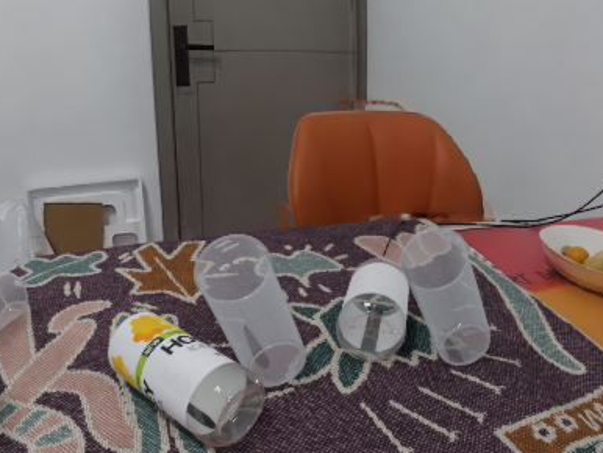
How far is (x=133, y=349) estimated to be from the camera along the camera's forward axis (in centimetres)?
31.9

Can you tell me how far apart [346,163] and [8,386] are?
77.3 cm

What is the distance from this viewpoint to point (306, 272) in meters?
0.561

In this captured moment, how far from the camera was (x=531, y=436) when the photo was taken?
1.032ft

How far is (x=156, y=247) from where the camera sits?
606mm

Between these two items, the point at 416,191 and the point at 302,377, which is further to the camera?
the point at 416,191

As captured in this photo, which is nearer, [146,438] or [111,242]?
[146,438]

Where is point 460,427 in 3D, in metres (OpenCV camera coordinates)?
(0.127, 0.147, 0.329)

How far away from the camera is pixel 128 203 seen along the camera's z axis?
1683mm

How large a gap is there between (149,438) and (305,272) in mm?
298

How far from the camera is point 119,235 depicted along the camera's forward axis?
5.510 ft

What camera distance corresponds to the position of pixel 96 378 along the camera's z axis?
349 millimetres

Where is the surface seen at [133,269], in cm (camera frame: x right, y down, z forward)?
(-19.9, 5.1, 54.0)

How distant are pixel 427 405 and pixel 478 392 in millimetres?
52

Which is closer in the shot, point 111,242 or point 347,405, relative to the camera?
point 347,405

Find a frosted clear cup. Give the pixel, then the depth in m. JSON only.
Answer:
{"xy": [235, 294], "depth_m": 0.390}

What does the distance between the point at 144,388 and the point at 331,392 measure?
0.147 metres

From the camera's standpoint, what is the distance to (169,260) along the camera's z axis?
0.574 meters
